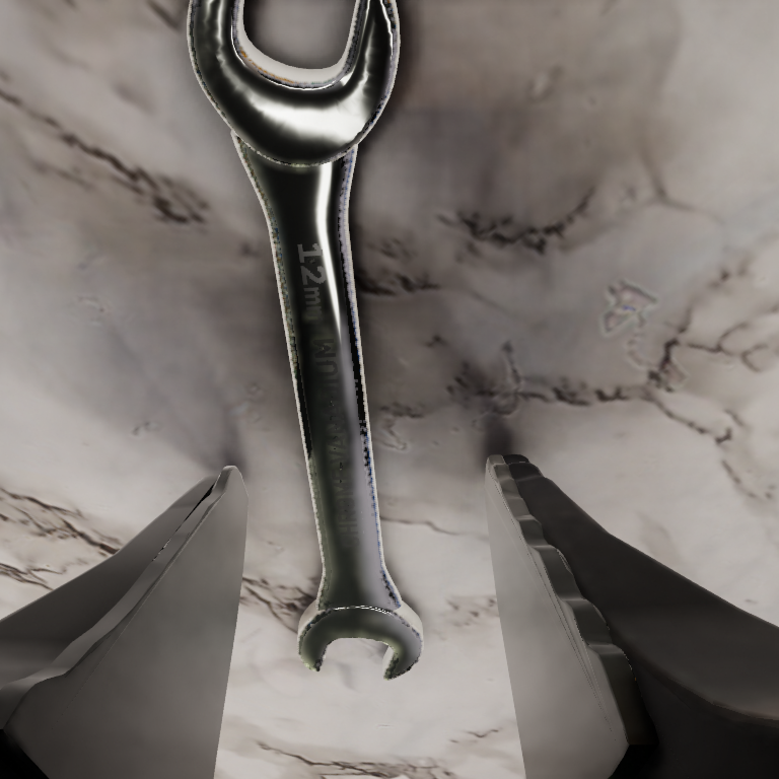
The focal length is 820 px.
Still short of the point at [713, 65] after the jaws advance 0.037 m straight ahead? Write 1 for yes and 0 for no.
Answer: 0
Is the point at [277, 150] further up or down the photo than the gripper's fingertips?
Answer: In the photo, the point at [277, 150] appears further up.
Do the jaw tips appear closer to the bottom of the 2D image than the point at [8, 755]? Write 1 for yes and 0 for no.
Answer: 0.
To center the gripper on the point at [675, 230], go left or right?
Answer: Right for the point at [675, 230].
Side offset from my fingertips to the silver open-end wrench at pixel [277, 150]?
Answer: 0.01 m left, roughly.
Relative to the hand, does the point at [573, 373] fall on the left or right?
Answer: Pretty sure it's right.
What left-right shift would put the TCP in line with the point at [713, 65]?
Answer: Looks like 0.05 m right.
